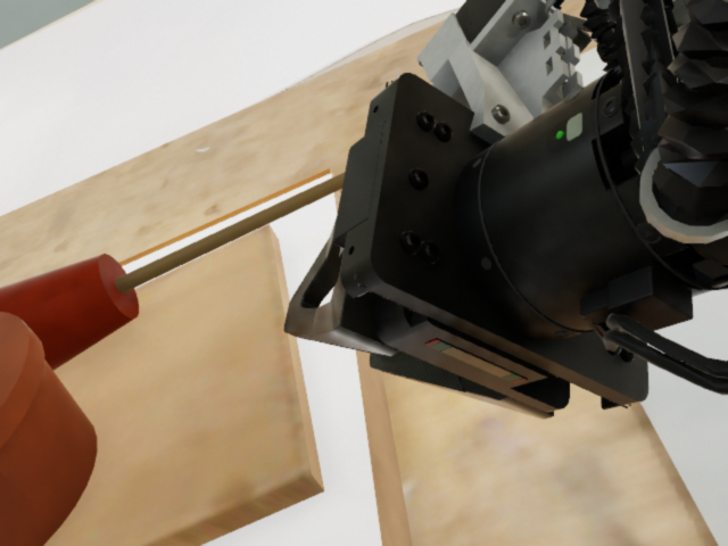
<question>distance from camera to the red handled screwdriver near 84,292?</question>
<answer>~0.365 metres</answer>
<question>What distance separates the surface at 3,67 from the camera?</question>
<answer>~1.689 metres</answer>
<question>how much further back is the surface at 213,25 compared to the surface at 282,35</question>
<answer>~0.198 metres</answer>
